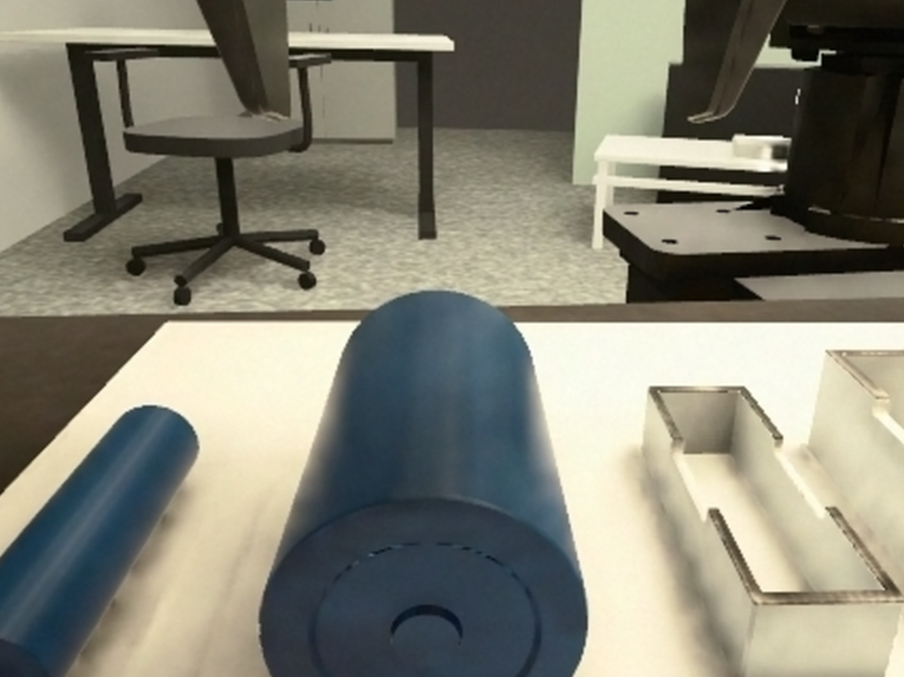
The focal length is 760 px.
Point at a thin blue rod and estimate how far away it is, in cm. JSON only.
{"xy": [32, 644], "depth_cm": 8.2}
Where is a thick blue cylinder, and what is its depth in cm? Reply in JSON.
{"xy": [385, 576], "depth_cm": 7.5}
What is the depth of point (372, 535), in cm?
7.2
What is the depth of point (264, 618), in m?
0.075
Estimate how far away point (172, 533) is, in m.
0.117
